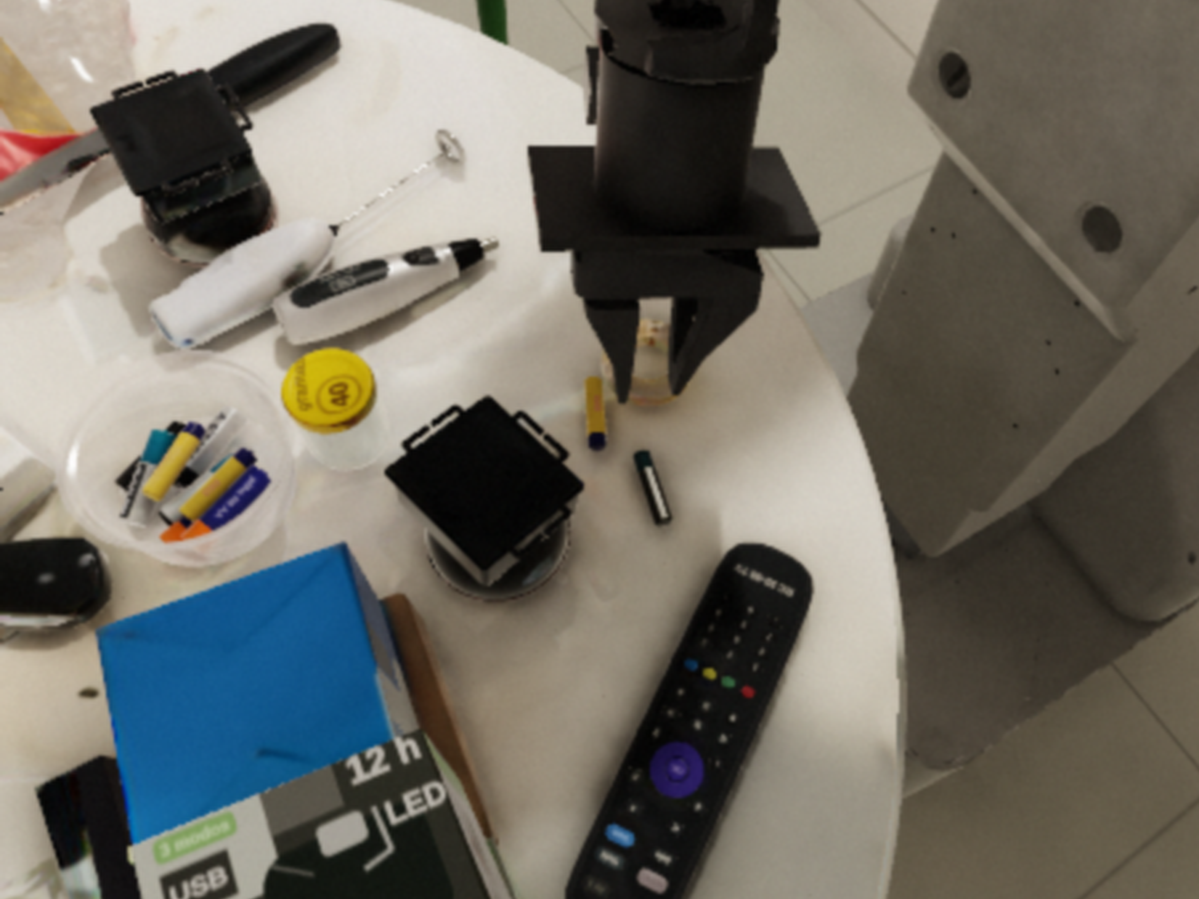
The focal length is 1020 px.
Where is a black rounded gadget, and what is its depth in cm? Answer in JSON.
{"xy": [43, 590], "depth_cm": 46.2}
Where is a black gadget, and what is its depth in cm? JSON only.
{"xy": [457, 491], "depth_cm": 44.1}
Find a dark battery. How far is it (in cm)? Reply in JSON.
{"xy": [648, 483], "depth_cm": 51.5}
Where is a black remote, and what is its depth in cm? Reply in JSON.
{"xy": [667, 844], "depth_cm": 43.1}
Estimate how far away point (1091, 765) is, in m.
1.200
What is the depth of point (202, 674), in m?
0.362
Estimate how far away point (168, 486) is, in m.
0.484
